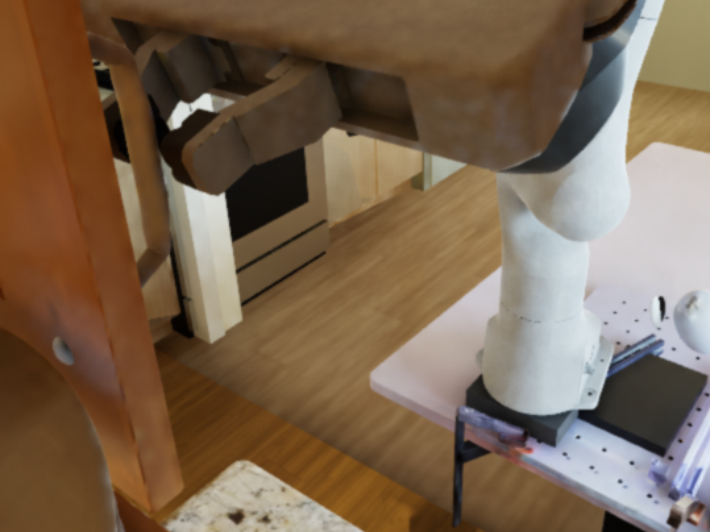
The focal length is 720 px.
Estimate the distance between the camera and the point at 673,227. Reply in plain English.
From where the picture was taken, the point at 673,227 is about 1.481 meters away.
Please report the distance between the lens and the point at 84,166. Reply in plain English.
Relative to the camera, the point at 84,166 sits at a depth of 0.174 meters.
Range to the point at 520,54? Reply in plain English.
The z-distance from the camera to the point at 520,54 is 0.176 meters.
